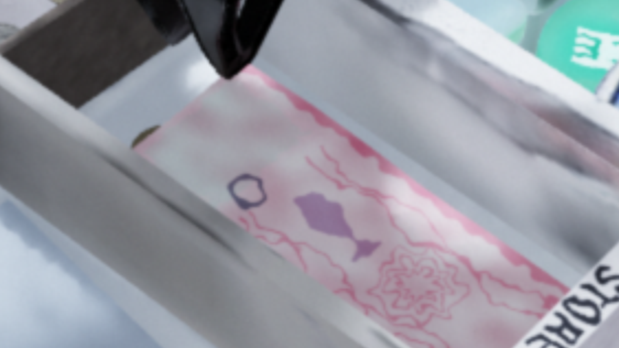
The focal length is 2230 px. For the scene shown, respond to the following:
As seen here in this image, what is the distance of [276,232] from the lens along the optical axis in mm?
720

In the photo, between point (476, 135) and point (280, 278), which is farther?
point (476, 135)

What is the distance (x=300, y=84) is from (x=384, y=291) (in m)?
0.10

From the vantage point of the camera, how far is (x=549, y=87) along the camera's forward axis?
699 millimetres

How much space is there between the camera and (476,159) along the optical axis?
0.73m

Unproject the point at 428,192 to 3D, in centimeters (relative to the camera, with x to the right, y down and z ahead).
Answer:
(3.9, 0.6, 73.6)

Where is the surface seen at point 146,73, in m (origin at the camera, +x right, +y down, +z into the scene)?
(-0.056, -0.035, 0.771)

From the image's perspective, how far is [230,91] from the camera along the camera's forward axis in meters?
0.76

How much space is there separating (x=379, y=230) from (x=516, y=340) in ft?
0.20

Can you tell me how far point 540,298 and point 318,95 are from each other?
0.368 ft

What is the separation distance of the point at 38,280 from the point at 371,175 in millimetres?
116

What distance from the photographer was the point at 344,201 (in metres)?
0.73

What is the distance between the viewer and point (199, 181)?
73.0cm

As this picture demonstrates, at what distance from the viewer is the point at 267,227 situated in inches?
28.38

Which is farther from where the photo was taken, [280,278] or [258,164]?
[258,164]

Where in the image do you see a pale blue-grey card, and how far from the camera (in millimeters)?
(5, 346), 690 millimeters

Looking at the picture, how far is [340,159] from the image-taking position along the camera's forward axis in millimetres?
741
